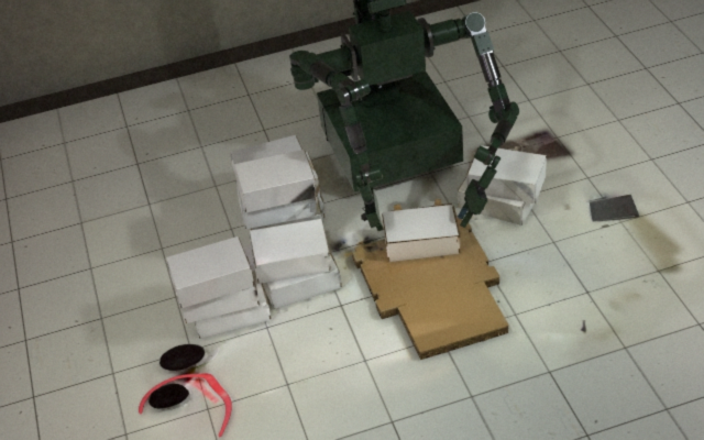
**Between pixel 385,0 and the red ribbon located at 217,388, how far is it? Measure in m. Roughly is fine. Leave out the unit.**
1.6

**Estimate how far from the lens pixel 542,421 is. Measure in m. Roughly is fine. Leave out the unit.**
4.0

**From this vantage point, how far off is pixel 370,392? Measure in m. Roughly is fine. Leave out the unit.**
4.1

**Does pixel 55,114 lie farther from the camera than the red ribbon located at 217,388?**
Yes.

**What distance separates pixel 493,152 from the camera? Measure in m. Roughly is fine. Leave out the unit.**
4.4

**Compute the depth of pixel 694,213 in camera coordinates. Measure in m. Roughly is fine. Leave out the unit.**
4.7

